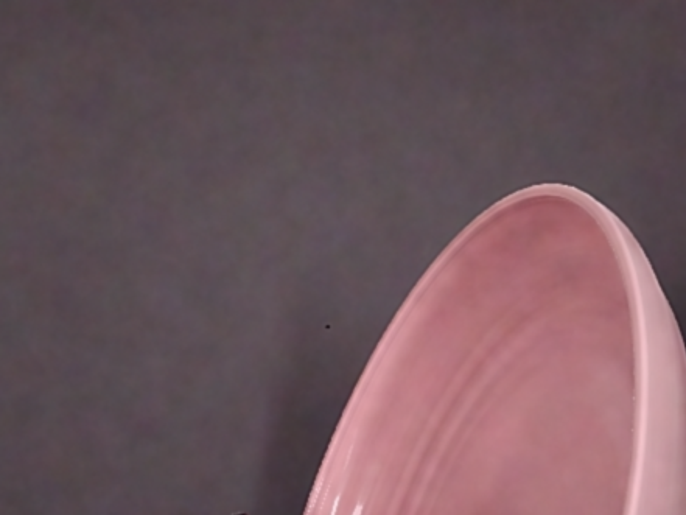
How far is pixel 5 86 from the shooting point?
756 mm

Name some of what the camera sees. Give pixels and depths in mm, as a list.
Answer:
- pink plate (489,497): 418 mm

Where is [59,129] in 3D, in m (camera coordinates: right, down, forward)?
(-0.124, -0.056, 0.721)

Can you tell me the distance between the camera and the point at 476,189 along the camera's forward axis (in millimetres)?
632

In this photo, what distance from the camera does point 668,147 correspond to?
0.626 meters

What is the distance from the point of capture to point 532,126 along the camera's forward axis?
0.652 meters

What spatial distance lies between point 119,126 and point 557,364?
35.1 cm

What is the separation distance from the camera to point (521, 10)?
711mm

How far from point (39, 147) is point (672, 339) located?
440 mm

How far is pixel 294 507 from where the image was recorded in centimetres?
53.5

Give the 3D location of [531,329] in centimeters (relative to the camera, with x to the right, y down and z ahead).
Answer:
(4.9, 1.9, 42.7)

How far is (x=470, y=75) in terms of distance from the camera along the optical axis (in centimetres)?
68.6

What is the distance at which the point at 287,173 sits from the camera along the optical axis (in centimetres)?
66.4
